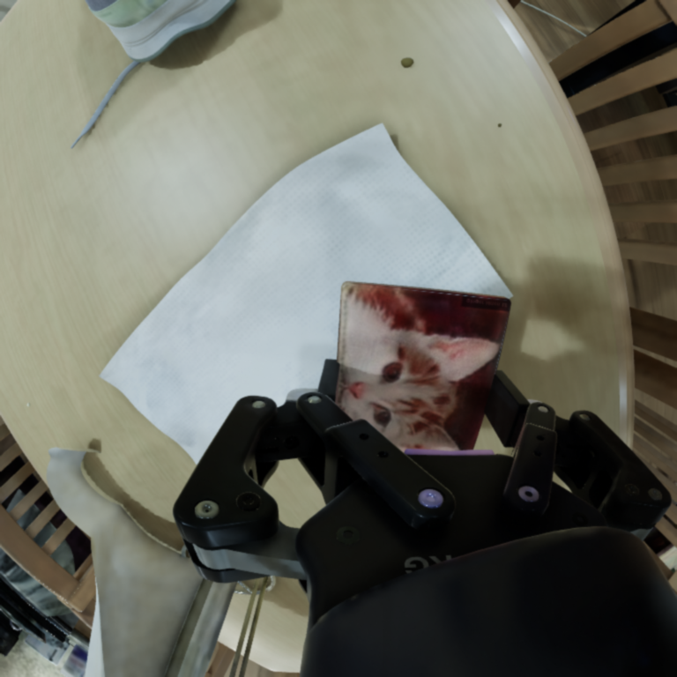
farther target (the spot at pixel (419,85), the white paper towel roll at pixel (152,611)) = the white paper towel roll at pixel (152,611)
spatial distance the white paper towel roll at pixel (152,611) to the paper towel holder at pixel (252,631) = 11.7 cm
range to the spot at pixel (240,215) = 20.2 cm
